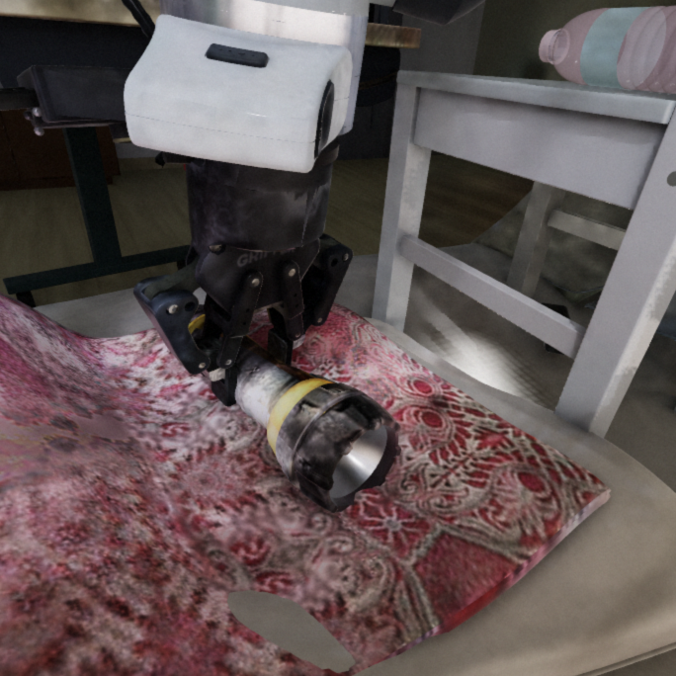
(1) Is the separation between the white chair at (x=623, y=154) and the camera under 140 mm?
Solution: no
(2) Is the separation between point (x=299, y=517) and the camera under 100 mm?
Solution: no
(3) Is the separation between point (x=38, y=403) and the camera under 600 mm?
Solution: yes
